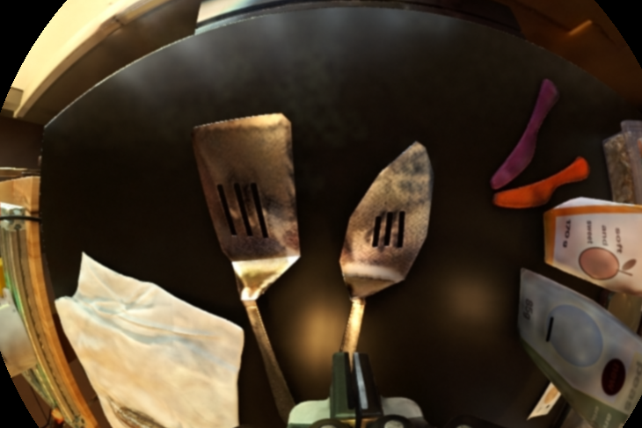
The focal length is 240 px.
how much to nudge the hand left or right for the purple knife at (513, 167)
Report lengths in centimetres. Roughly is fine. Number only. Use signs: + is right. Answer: +15
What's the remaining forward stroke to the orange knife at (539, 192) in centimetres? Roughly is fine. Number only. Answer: 8
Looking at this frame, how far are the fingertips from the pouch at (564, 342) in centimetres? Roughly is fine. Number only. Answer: 17
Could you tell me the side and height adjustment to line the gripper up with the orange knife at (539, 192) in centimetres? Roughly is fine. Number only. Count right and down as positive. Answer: +19, -9
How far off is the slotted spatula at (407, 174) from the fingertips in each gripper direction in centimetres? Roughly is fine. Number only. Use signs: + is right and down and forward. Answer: +4, -9, +5
